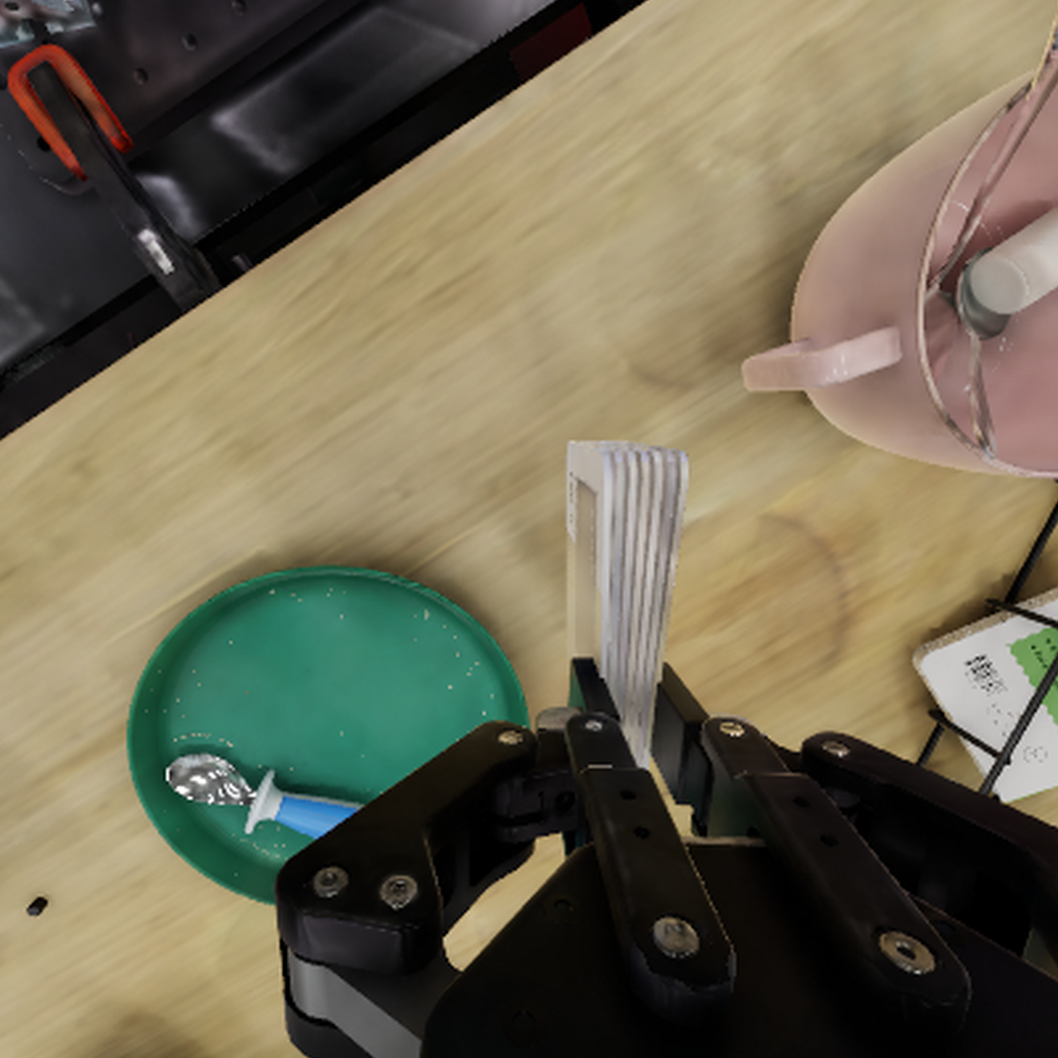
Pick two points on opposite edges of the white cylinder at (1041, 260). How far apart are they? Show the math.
Physical size ≈ 2.5 cm
Edge pixels: (1021, 230), (1057, 285)
Size in pixels = √((1057 − 1021)² + (285 − 230)²) = 66 px
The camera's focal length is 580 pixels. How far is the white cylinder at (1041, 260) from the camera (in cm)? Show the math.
Distance from the camera = focal length × physical size ÷ size in pixels = 580 × 2.5 ÷ 66 = 22.0 cm
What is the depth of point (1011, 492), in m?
0.293
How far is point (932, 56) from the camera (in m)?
0.237
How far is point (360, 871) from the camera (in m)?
0.082
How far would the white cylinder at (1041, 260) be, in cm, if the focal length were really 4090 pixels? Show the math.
Distance from the camera = focal length × physical size ÷ size in pixels = 4090 × 2.5 ÷ 66 = 154.9 cm
